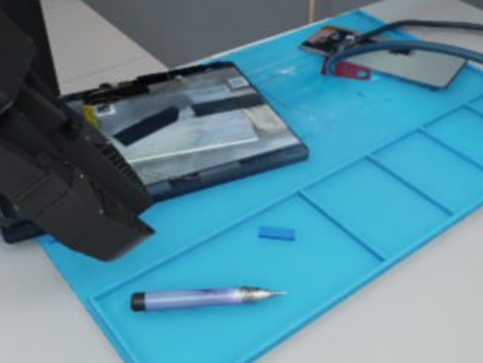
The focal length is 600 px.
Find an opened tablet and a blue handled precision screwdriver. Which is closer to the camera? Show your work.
Opened tablet: pixel (274, 139), depth: about 49.6 cm
Blue handled precision screwdriver: pixel (212, 297), depth: about 36.7 cm
Depths: 36.7 < 49.6
Closer to the camera: blue handled precision screwdriver
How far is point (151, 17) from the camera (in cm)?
213.7
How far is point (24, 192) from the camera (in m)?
0.29
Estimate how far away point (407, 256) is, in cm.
41.3
